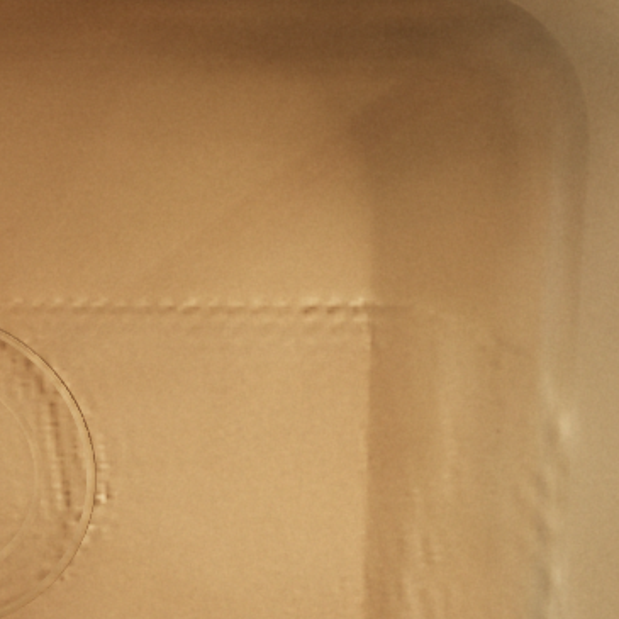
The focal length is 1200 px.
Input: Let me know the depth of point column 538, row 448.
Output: 20.1 centimetres
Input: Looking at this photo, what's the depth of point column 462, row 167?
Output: 19.4 centimetres
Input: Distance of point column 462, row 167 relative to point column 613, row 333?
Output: 3.9 centimetres
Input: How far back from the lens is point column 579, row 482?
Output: 18.9 centimetres
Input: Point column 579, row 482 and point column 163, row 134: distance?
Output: 8.5 centimetres
